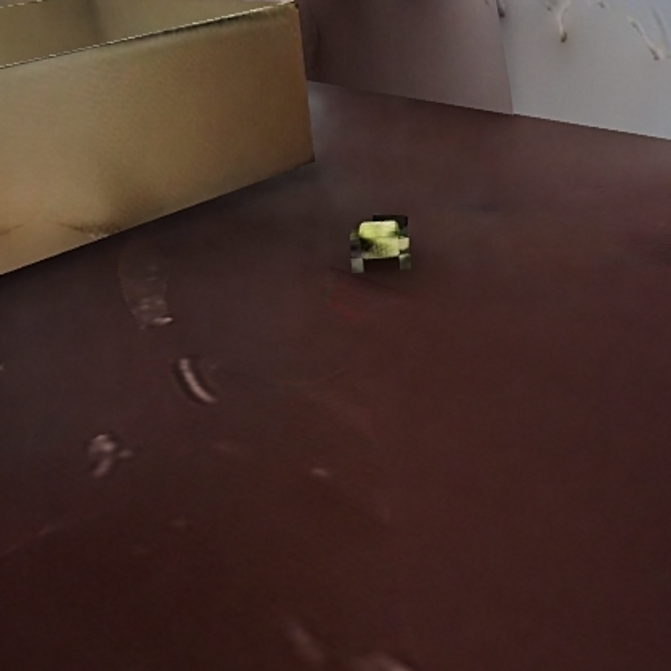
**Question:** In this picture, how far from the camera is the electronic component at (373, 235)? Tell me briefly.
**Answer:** The electronic component at (373, 235) sits 19.9cm from the camera.

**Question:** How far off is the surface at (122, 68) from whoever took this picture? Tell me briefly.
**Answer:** The depth of the surface at (122, 68) is 22.4cm.

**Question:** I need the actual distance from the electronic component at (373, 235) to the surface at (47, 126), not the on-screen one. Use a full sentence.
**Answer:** The estimated distance from the surface at (47, 126) to the electronic component at (373, 235) is 9.4cm.

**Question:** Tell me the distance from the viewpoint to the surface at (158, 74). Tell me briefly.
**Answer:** The scene depth at the surface at (158, 74) is 23.1cm.

